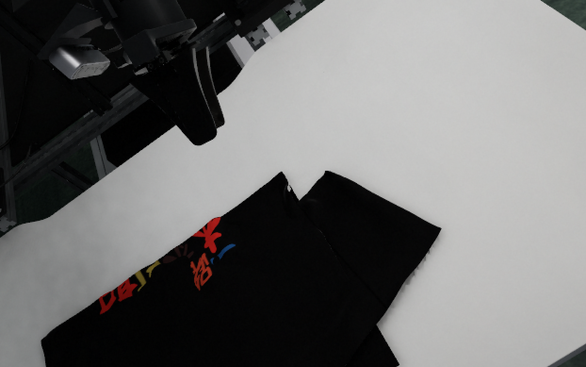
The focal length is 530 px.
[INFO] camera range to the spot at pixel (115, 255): 79.2 cm
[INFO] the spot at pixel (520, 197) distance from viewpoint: 58.9 cm
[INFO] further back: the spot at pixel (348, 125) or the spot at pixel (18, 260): the spot at pixel (18, 260)
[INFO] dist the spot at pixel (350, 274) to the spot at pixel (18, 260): 58.7 cm
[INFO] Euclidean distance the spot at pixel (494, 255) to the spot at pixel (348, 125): 25.9 cm
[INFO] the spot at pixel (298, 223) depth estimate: 68.2 cm
